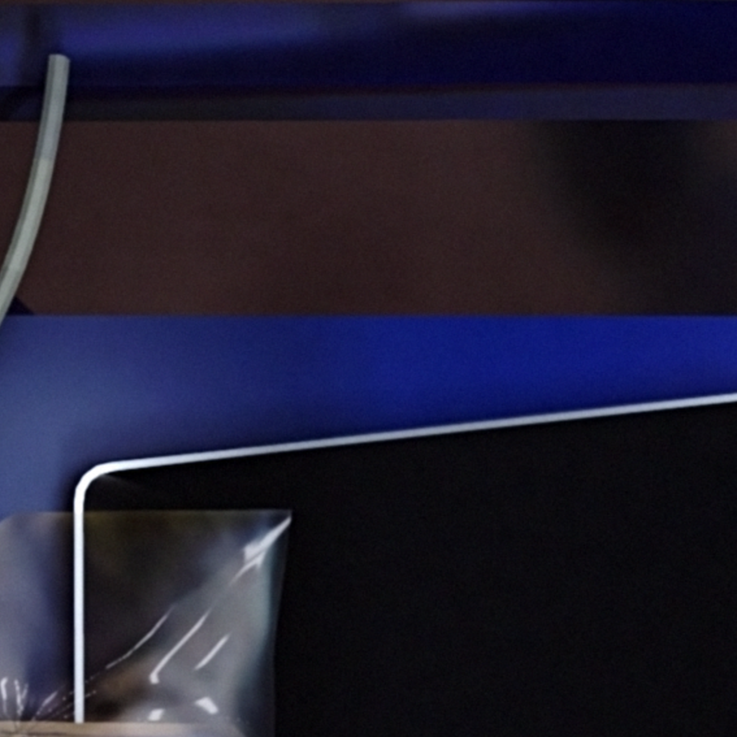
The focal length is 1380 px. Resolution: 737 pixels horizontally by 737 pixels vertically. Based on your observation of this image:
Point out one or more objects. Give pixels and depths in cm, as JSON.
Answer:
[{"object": "black phone", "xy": [684, 633], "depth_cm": 28.9}]

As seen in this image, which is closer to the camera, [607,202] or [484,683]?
[484,683]

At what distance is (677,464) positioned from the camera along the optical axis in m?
0.298

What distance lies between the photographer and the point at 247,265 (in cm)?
96.1

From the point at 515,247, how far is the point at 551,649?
682 mm

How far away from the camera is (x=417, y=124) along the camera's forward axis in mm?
980

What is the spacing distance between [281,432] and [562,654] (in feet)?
0.265

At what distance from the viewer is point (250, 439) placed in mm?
316

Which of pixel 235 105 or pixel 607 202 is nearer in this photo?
pixel 235 105

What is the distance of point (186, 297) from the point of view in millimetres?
958

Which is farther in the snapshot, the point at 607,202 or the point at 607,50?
the point at 607,202

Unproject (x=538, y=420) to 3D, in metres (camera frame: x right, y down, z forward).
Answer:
(0.037, 0.011, 0.302)

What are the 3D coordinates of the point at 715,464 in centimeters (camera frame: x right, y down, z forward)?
(7.6, 2.1, 29.7)

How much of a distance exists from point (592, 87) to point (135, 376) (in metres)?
0.136

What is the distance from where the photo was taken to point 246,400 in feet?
1.044

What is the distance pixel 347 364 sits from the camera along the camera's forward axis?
319mm

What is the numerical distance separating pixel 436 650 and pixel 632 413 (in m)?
0.067

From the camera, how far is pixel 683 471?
29.7 centimetres
